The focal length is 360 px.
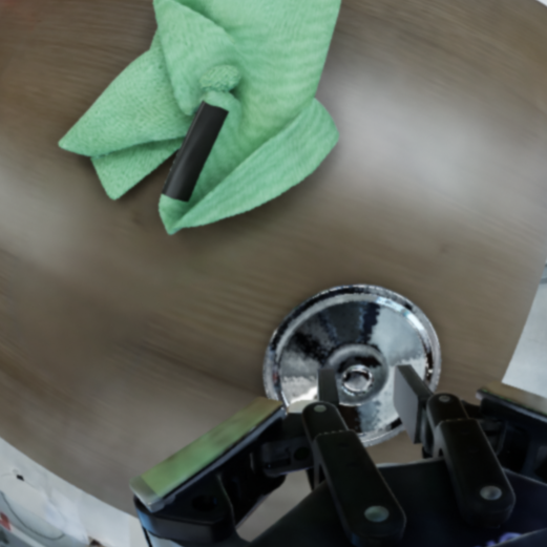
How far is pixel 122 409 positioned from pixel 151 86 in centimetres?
18.6

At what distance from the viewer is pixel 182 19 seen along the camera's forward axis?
13.6 cm

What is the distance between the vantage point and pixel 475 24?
6.27 inches

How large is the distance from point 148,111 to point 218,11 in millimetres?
60

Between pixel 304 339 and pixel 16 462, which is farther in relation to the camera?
pixel 16 462

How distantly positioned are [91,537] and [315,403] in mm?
1563

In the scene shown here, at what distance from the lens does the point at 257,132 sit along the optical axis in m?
0.154

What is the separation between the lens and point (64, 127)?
187 mm

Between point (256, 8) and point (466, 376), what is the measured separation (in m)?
0.221

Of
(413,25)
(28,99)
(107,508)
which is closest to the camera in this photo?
(413,25)

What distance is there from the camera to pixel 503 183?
0.170 meters

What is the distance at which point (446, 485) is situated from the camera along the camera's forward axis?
0.236 feet

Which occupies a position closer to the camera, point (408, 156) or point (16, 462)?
point (408, 156)

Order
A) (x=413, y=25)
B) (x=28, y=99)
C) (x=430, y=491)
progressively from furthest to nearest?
(x=28, y=99) > (x=413, y=25) > (x=430, y=491)

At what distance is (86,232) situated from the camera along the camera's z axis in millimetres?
193

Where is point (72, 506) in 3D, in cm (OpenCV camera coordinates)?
(-77.0, 89.6, 104.3)

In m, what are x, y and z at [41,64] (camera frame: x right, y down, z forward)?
(-0.163, -0.136, 0.184)

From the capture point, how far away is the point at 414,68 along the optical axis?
167mm

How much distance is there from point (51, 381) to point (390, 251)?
0.747 feet

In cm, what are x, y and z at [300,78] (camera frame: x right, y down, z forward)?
(1.1, -8.5, 14.1)

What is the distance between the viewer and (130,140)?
0.168 metres

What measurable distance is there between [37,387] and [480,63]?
13.95 inches

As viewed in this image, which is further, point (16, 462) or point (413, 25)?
point (16, 462)
